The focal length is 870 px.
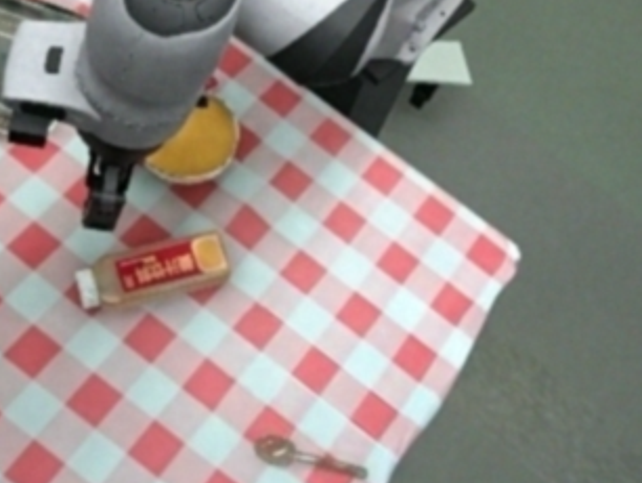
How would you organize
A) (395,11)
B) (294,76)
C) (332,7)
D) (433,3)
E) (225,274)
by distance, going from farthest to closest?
1. (433,3)
2. (395,11)
3. (225,274)
4. (294,76)
5. (332,7)

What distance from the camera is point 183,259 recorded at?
973 mm

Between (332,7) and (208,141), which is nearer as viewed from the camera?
(332,7)

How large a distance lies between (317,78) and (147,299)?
1.417 ft

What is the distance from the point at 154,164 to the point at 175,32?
1.630 feet

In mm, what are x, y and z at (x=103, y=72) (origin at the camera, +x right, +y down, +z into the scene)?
(-137, -108, 566)

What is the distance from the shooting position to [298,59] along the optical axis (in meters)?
0.602

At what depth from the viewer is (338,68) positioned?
60.6cm

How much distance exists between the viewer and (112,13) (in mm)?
517

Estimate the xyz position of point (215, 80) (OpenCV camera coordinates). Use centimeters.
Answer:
(-12.9, -19.9, 107.9)

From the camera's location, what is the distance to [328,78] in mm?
616

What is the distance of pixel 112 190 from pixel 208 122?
0.334 m

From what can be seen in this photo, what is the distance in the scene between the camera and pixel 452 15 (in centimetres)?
117.6

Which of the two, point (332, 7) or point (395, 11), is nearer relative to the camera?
point (332, 7)

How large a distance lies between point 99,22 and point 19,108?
12.7 cm

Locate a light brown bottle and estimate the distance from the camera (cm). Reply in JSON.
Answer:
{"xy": [191, 253], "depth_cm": 97.7}

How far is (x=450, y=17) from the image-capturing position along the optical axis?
117.4cm

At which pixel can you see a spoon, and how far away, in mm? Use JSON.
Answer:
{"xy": [282, 450], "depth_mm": 959}

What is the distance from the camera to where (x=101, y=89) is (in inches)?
23.45
